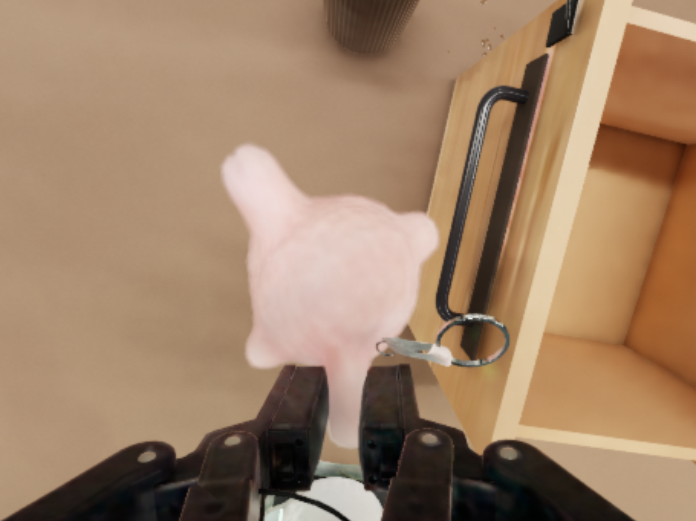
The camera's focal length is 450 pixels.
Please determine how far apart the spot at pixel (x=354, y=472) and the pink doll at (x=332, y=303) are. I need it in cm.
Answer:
I get 54.0 cm.
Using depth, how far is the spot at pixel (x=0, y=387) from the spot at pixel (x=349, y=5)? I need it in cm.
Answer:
Approximately 60.4 cm.
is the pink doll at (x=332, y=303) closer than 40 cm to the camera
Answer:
yes
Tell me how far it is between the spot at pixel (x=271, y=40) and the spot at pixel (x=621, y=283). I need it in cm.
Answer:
53.6 cm
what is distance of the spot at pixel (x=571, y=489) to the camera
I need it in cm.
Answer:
The depth is 8.8 cm.
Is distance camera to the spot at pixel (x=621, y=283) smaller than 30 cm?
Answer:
no
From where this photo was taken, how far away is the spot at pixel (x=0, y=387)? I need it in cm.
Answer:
58.7 cm, roughly.
